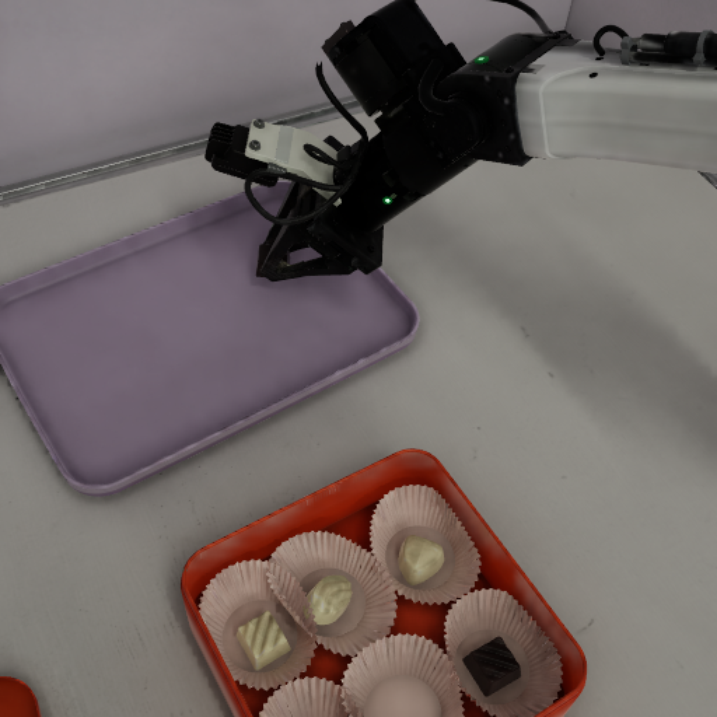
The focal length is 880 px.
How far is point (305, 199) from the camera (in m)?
0.663
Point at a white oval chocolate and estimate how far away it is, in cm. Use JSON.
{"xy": [339, 593], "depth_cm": 55.8}
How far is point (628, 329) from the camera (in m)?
0.742
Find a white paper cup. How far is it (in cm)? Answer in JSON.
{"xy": [404, 521], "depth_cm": 61.1}
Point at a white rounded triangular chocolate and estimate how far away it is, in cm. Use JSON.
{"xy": [422, 566], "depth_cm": 57.5}
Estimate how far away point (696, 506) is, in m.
0.638
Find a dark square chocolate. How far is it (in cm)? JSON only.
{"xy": [490, 672], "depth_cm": 53.4}
